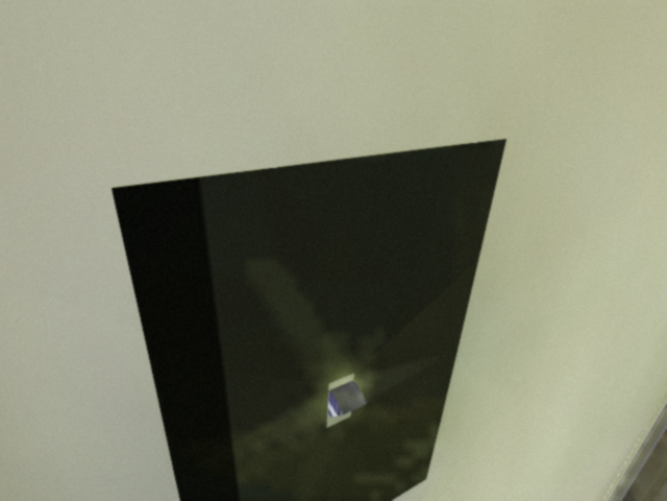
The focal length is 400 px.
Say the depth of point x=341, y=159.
0.070 m
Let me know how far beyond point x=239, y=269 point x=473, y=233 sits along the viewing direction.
0.029 m
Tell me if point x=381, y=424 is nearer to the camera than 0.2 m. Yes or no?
yes
